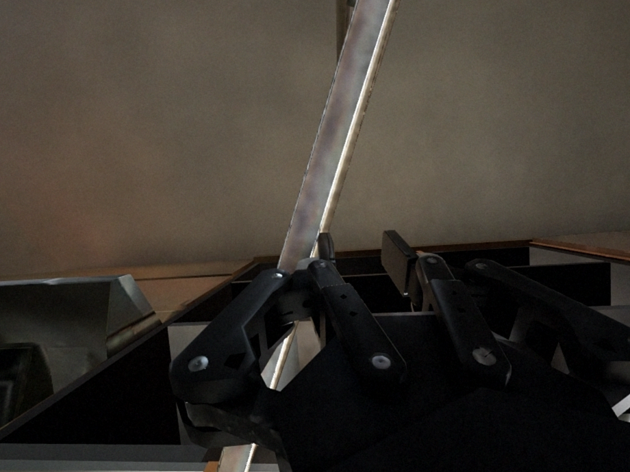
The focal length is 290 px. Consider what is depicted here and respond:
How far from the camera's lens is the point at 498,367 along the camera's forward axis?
7.0 centimetres

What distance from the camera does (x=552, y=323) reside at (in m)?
0.097

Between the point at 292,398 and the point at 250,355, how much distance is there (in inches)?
0.65

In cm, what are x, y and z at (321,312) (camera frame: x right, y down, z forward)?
(0.2, 2.8, 10.5)

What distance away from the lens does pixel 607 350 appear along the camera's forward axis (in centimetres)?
8.0

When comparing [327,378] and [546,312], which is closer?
[327,378]

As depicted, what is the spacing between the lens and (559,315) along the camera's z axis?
9.5 centimetres

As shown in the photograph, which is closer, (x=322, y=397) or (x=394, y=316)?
(x=322, y=397)

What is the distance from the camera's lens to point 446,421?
0.042 meters

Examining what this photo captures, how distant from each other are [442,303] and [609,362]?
0.134ft

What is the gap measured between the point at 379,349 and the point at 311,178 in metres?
0.100

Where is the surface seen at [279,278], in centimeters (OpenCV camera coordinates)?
(-1.5, 1.7, 11.7)

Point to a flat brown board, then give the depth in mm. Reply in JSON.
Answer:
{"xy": [623, 243], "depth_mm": 837}

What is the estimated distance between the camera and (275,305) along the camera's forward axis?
11.8cm

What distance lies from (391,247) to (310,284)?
0.183 ft

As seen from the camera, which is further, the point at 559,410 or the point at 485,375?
the point at 485,375

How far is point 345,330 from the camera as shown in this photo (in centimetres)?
8.2

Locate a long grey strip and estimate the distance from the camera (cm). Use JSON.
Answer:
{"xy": [335, 159], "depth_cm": 15.0}

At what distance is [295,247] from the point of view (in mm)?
156
